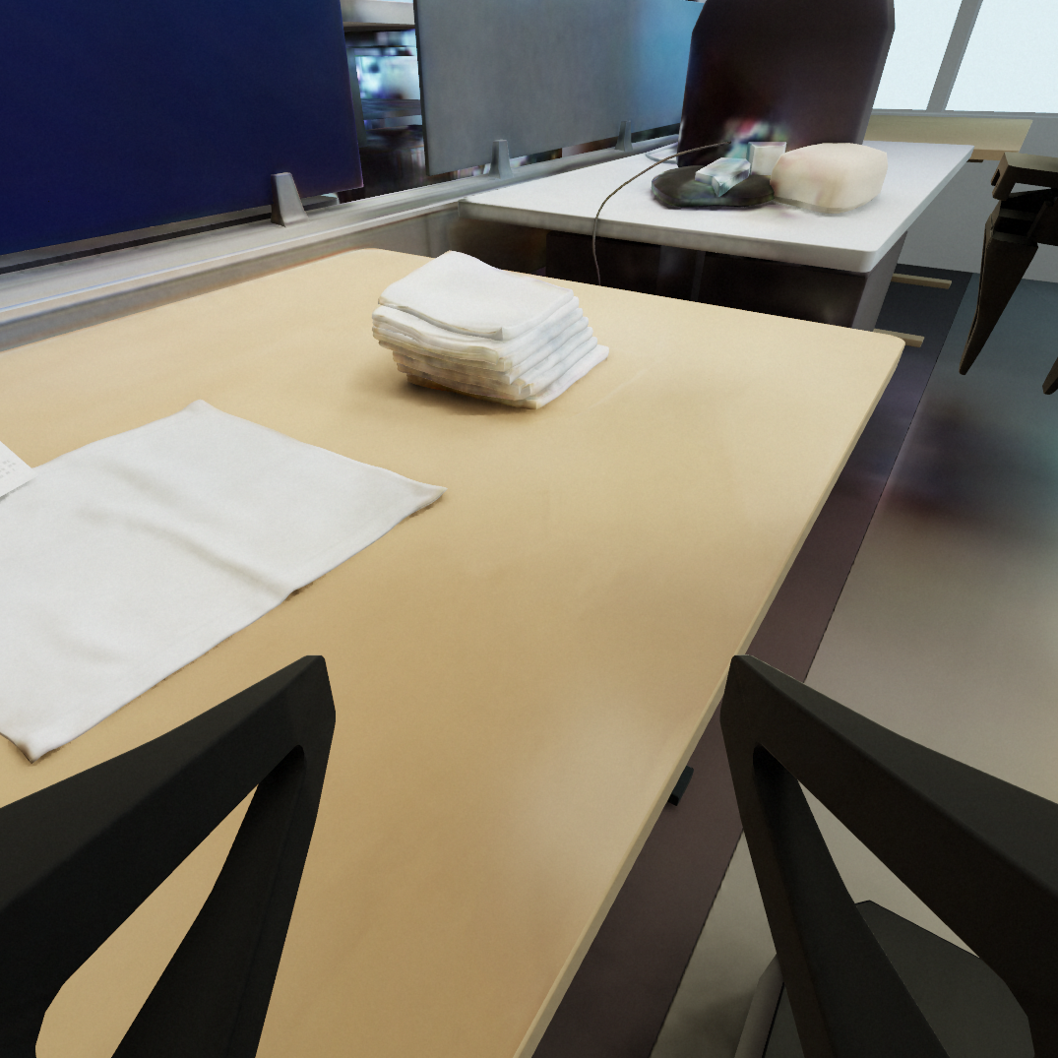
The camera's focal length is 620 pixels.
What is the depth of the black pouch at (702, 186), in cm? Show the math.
Actual size ≈ 22.5 cm
Opposite edges: (651, 186), (771, 186)
Apparent size = 771 - 651 = 120 px
Distance from the camera = focal length × actual size / apparent size = 620 × 22.5 / 120 = 116.2 cm
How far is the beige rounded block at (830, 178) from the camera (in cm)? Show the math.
Actual size ≈ 20.2 cm
Opposite edges: (770, 178), (884, 178)
Apparent size = 884 - 770 = 114 px
Distance from the camera = focal length × actual size / apparent size = 620 × 20.2 / 114 = 109.9 cm
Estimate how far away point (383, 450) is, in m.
0.536
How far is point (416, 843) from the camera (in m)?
0.267
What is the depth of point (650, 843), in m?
1.024
